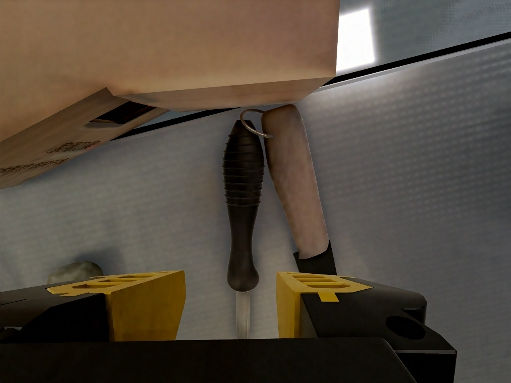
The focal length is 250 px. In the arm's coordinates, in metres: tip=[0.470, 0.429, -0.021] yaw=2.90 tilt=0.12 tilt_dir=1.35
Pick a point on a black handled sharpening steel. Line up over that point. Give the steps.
Black handled sharpening steel: pixel (238, 171)
Going straight down, the gripper lands at: (236, 251)
Error right in the picture ~ 0.002 m
Error up in the picture ~ 0.049 m
Picture right, in the arm's axes = (cos(yaw), sin(yaw)) = (cos(2.90), sin(2.90)) = (-0.971, 0.239)
Picture up, in the arm's axes = (-sin(yaw), cos(yaw)) = (-0.239, -0.971)
Move = error right * picture right + error up * picture up = 0.002 * (-0.971, 0.239) + 0.049 * (-0.239, -0.971) = (-0.014, -0.047) m
Goal = tip + move = (0.470, 0.429) + (-0.014, -0.047) = (0.456, 0.382) m
Length of the move = sqrt((-0.014)**2 + (-0.047)**2) = 0.049 m
Lined up before moving (within 0.02 m)? 0.049 >= 0.02, so no
